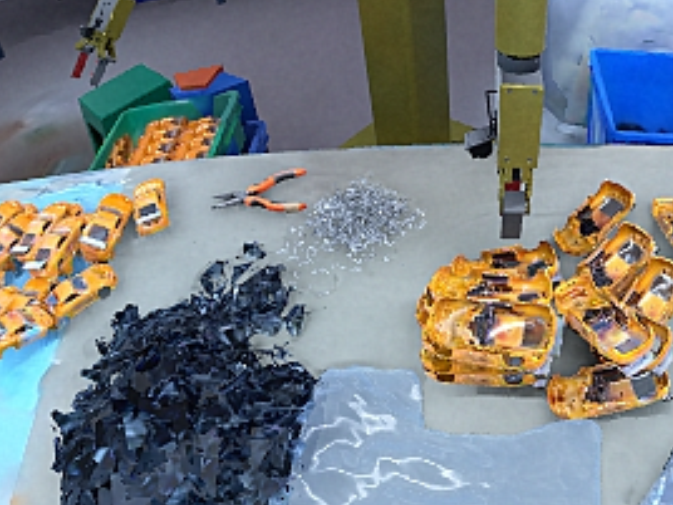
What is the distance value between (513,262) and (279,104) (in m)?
1.89

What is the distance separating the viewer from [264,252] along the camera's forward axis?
0.83 meters

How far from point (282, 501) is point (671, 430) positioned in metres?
0.41

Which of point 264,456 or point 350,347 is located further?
point 350,347

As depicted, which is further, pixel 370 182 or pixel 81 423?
pixel 370 182

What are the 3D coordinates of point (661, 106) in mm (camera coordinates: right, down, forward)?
(1088, -519, 1813)

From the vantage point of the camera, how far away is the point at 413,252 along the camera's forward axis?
79.0cm

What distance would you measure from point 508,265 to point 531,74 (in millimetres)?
291

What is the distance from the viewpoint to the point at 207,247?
865 mm

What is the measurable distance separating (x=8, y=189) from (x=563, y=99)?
1.72 meters

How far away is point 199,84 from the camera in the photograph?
1.59 m

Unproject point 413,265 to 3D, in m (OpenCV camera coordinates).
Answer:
(0.098, 0.016, 0.775)

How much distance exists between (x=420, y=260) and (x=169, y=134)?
996 mm

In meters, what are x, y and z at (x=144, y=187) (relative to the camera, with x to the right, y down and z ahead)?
(-0.316, -0.110, 0.963)

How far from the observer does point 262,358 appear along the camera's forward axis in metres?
0.71

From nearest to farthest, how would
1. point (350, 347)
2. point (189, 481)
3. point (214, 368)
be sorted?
1. point (189, 481)
2. point (214, 368)
3. point (350, 347)

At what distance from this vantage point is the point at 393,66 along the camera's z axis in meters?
1.28

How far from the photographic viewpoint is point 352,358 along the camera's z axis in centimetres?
68.9

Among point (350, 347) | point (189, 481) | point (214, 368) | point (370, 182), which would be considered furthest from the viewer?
point (370, 182)

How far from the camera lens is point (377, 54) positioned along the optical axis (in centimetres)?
128.3

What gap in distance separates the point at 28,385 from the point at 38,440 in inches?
3.76

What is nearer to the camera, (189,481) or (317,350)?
(189,481)

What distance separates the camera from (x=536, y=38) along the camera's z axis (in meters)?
0.50
